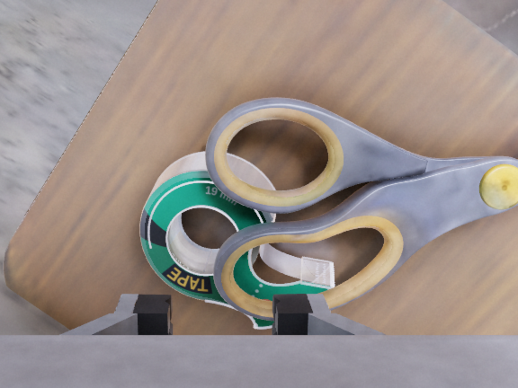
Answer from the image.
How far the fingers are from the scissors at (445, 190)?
9.6 centimetres.
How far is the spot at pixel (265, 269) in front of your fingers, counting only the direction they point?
8.4 centimetres.
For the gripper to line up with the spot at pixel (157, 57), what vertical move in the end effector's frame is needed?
Up: 7.5 centimetres.
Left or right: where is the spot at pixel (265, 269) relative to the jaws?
Right.
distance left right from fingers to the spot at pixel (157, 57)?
Left: 2.5 centimetres.
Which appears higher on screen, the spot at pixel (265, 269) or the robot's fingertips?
The spot at pixel (265, 269).
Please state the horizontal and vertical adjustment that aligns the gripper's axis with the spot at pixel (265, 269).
Right: 1.9 centimetres, then down: 1.5 centimetres.
